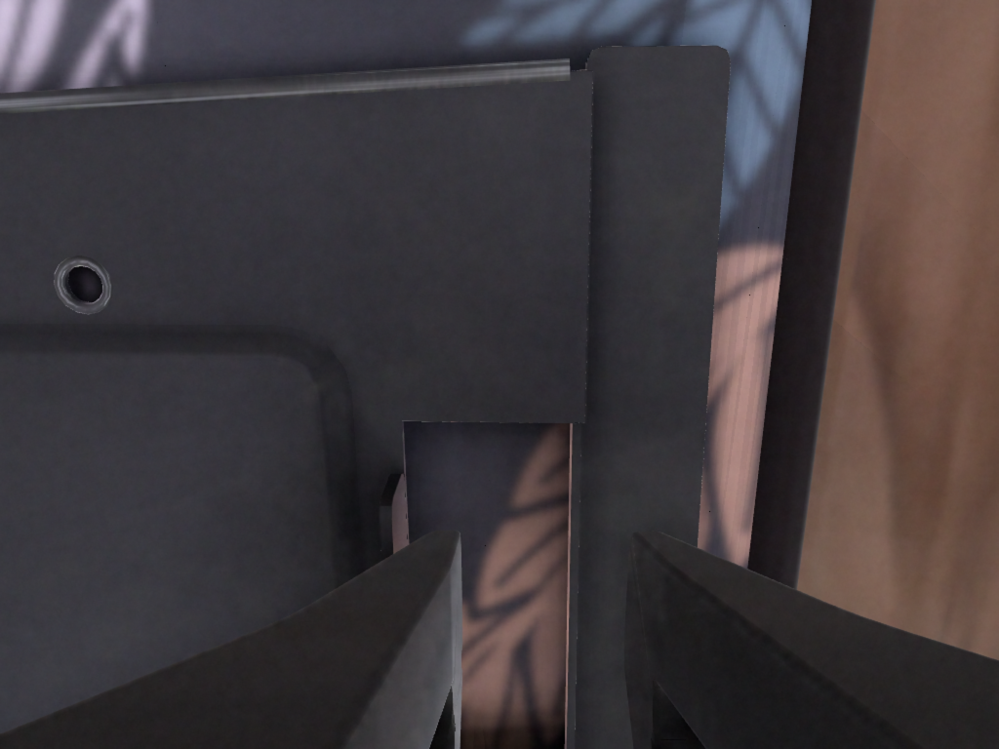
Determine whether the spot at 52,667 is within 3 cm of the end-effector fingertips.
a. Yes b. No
b. No
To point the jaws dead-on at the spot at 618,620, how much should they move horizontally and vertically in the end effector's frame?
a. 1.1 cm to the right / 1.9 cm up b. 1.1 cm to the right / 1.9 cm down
b. 1.1 cm to the right / 1.9 cm down
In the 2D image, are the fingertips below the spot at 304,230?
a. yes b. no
a. yes
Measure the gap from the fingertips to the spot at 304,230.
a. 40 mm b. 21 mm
a. 40 mm
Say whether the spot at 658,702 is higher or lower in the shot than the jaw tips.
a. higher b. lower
b. lower
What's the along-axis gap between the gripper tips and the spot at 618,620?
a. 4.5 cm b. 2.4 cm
b. 2.4 cm
